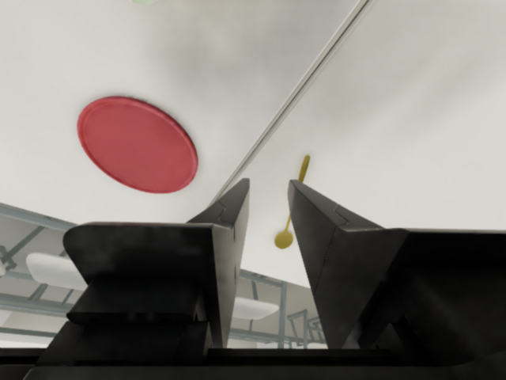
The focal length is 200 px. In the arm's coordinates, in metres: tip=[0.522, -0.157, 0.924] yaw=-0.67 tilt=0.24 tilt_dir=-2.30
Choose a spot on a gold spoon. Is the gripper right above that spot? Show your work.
Gold spoon: pixel (287, 238)
Where the gripper would land: (259, 27)
Gap right in the picture ~ 0.039 m
Gap up in the picture ~ -0.138 m
Picture right, in the arm's axes = (cos(yaw), sin(yaw)) = (cos(-0.67), sin(-0.67)) = (0.784, -0.621)
Picture up, in the arm's axes = (-sin(yaw), cos(yaw)) = (0.621, 0.784)
Move = gap right * picture right + gap up * picture up = 0.039 * (0.784, -0.621) + (-0.138) * (0.621, 0.784) = (-0.055, -0.132) m
New position = tip + move = (0.522, -0.157) + (-0.055, -0.132) = (0.467, -0.289) m
Distance to move = sqrt((-0.055)**2 + (-0.132)**2) = 0.143 m
Lined up (within 0.02 m)? 0.143 >= 0.02, so no
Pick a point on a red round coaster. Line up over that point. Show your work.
Red round coaster: pixel (129, 137)
Where the gripper would land: (259, 27)
Gap right in the picture ~ -0.104 m
Gap up in the picture ~ -0.004 m
Picture right, in the arm's axes = (cos(yaw), sin(yaw)) = (cos(-0.67), sin(-0.67)) = (0.784, -0.621)
Picture up, in the arm's axes = (-sin(yaw), cos(yaw)) = (0.621, 0.784)
Move = gap right * picture right + gap up * picture up = -0.104 * (0.784, -0.621) + (-0.004) * (0.621, 0.784) = (-0.084, 0.061) m
New position = tip + move = (0.522, -0.157) + (-0.084, 0.061) = (0.438, -0.096) m
Distance to move = sqrt((-0.084)**2 + 0.061**2) = 0.104 m
Lined up to begin with (within 0.02 m)? 0.104 >= 0.02, so no
